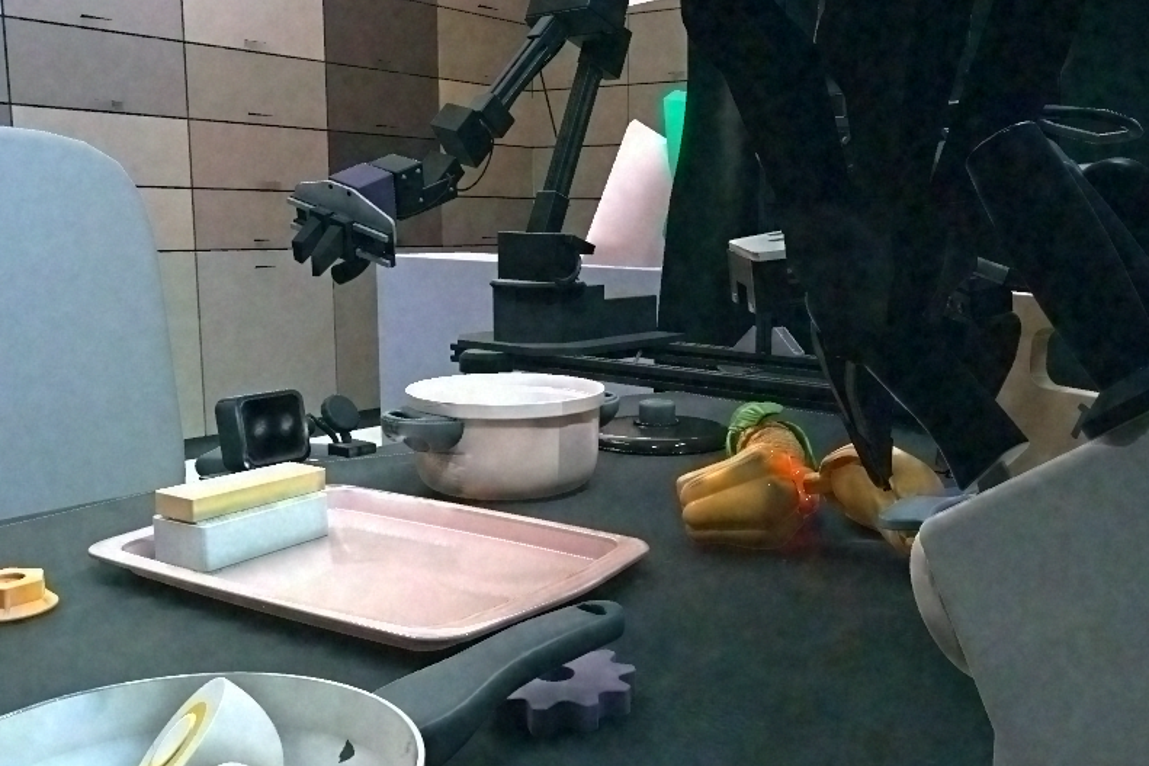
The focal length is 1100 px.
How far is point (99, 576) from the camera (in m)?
0.485
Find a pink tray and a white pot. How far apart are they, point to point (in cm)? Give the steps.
Pink tray: at (381, 550), depth ~ 51.6 cm
White pot: at (522, 448), depth ~ 60.6 cm
Difference in the image plane ~ 6.8 cm
Depth difference = 60.6 - 51.6 = 9.0 cm
Straight-line distance = sqrt(difference in the image plane**2 + depth difference**2) = sqrt(6.8**2 + 9.0**2) = 11.3 cm
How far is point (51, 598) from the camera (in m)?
0.447
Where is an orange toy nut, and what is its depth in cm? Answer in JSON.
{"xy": [22, 585], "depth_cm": 43.4}
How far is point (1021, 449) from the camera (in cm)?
21.2
